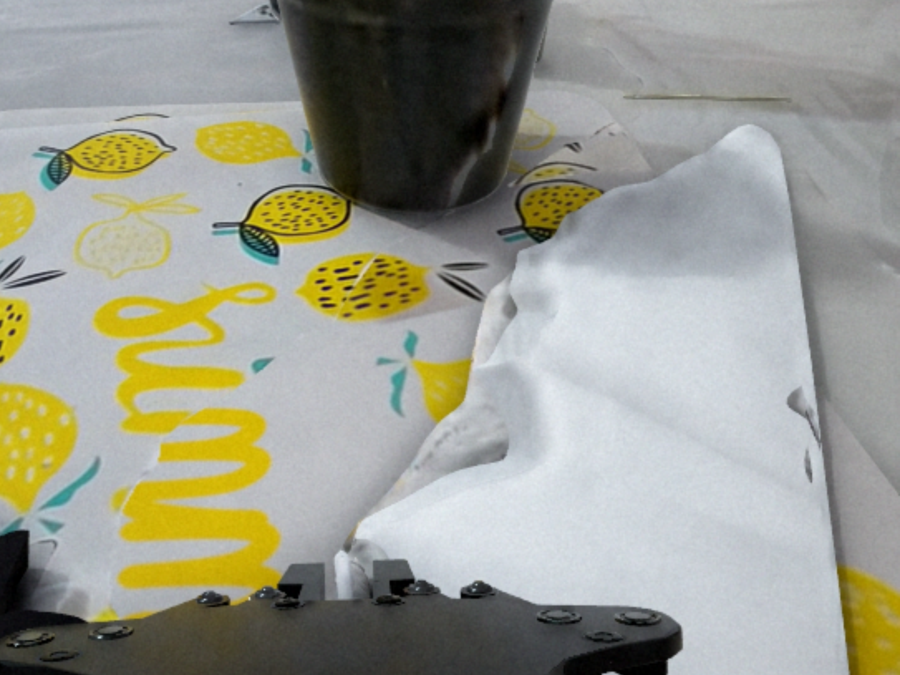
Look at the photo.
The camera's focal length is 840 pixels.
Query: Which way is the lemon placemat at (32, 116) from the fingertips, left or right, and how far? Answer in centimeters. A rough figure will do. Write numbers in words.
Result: Left: fifteen centimetres
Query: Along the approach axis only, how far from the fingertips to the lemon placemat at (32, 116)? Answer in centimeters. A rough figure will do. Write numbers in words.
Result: Nineteen centimetres
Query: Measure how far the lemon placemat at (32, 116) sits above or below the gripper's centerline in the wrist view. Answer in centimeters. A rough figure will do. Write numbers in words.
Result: Up: seventeen centimetres
